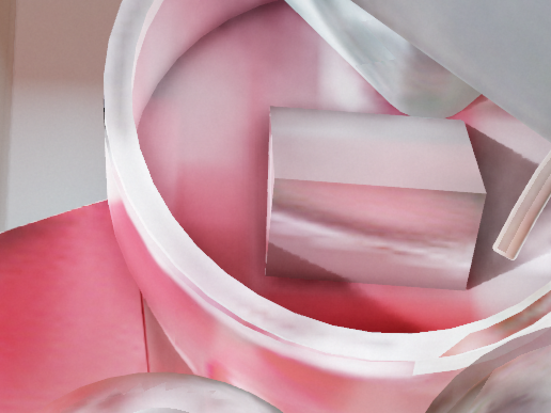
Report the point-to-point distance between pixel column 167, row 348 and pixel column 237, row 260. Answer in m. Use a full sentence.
A string stretched from pixel column 167, row 348 to pixel column 237, row 260 would measure 0.021 m.
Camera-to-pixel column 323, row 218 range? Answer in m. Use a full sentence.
The z-distance from the camera to pixel column 323, row 218 is 0.498 m.
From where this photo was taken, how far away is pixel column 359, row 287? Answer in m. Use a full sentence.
In camera coordinates, pixel column 359, row 287 has a depth of 0.516 m.
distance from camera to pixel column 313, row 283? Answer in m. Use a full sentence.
Pixel column 313, row 283 has a depth from the camera of 0.517 m.
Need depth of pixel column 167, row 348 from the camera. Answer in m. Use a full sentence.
Pixel column 167, row 348 has a depth from the camera of 0.518 m.
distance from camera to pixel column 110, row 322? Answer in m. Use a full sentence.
The scene depth at pixel column 110, row 322 is 0.509 m.
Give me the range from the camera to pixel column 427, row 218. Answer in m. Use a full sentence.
By my estimate, pixel column 427, row 218 is 0.496 m from the camera.
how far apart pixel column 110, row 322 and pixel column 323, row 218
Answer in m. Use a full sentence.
Measured point to point, pixel column 110, row 322 and pixel column 323, row 218 are 0.044 m apart.
